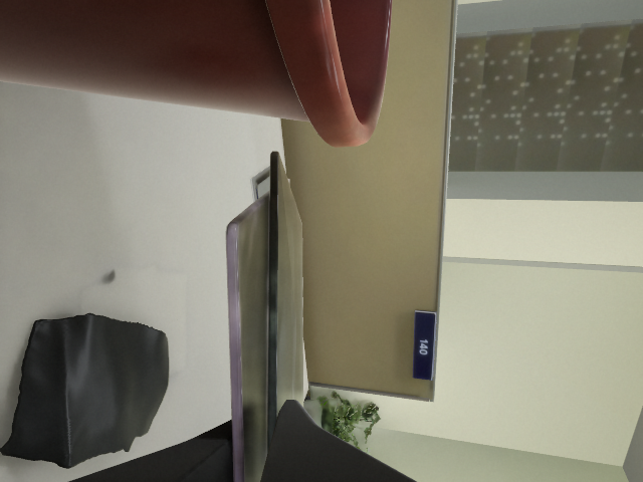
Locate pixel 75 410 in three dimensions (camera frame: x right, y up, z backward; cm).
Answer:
(-21.6, -14.9, -36.3)

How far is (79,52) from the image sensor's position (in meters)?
0.191

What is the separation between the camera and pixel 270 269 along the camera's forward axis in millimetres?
104

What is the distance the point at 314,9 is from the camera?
0.405 feet

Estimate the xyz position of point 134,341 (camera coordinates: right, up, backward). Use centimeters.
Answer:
(-20.3, -10.9, -44.7)

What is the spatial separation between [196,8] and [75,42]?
2.97 inches

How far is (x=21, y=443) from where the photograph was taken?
1.103ft

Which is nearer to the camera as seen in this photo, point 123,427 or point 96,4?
point 96,4

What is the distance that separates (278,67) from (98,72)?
4.13 inches

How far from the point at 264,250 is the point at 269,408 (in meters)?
0.039

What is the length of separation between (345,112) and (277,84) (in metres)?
0.032

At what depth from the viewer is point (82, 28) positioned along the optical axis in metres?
0.173

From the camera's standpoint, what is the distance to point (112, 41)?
17.6 cm

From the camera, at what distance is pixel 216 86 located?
0.191 meters

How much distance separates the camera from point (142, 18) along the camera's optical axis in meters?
0.158

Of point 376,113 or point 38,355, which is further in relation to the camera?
point 38,355

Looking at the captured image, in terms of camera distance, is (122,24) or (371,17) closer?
(122,24)
